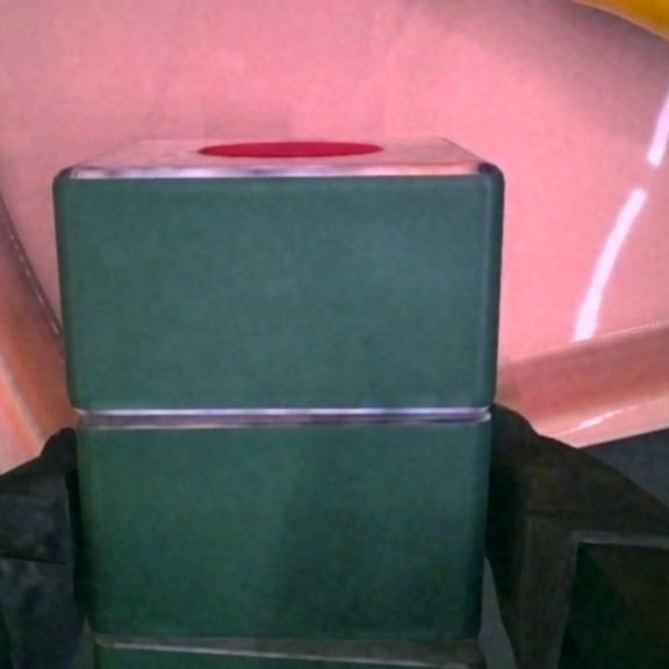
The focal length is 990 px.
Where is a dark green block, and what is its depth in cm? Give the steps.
Pixel: (350, 245)
Opposite edges: (58, 277), (501, 274)
Span in pixels = √((501 − 58)² + (277 − 274)²) = 443 px
Actual span ≈ 3.7 cm
Distance = focal length × actual span ÷ span in pixels = 990 × 3.7 ÷ 443 = 8.3 cm
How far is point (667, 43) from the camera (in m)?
0.153
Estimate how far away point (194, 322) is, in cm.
8.3
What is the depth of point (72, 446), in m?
0.103
